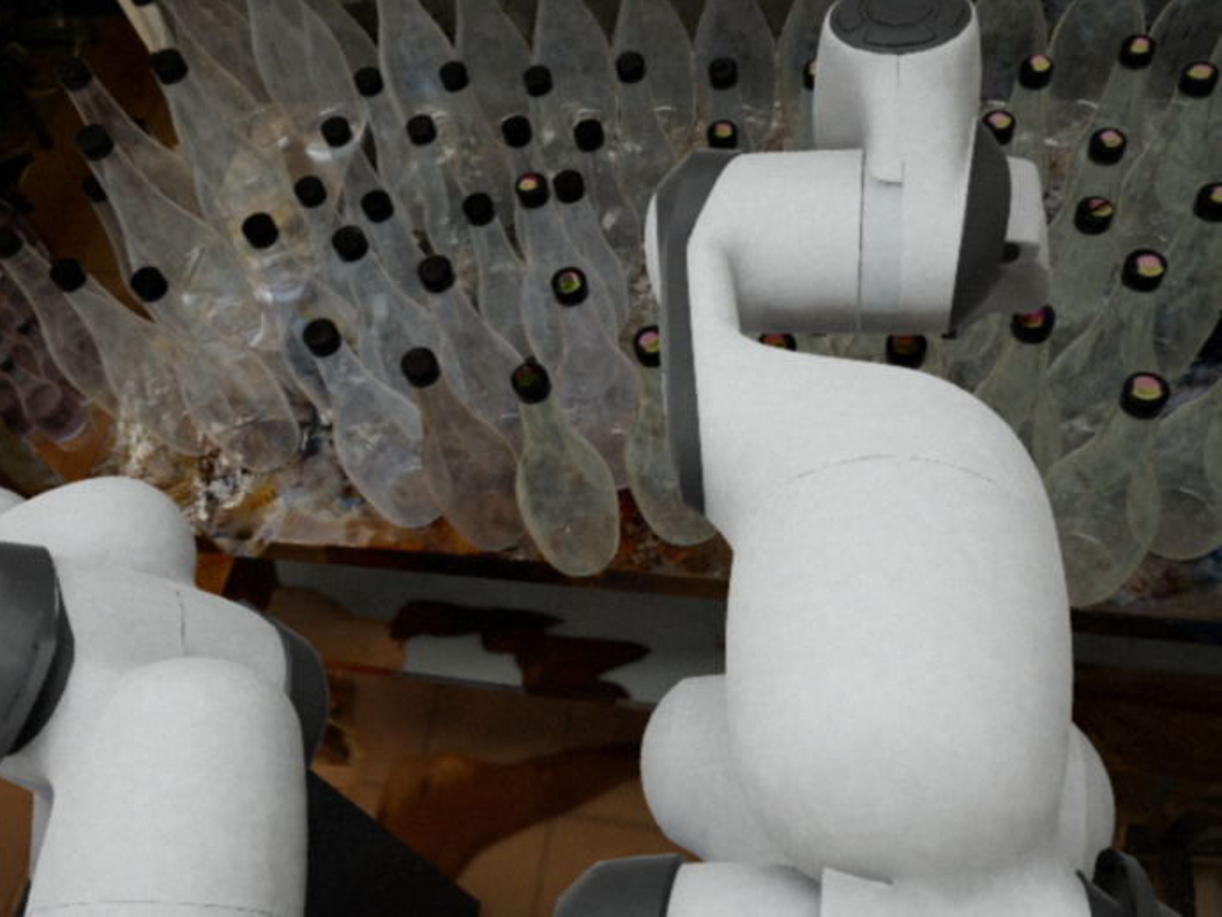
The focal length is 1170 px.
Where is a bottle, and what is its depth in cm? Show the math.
Pixel: (283, 57)
Edge pixels: (252, 42), (313, 12)
Apparent size = √((313 - 252)² + (42 - 12)²) = 68 px
Physical size ≈ 7.3 cm
Distance from the camera = focal length · physical size / apparent size = 1170 · 7.3 / 68 = 125.6 cm
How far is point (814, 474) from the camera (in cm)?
38.5
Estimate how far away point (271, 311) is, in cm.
126.6
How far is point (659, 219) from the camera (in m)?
0.603
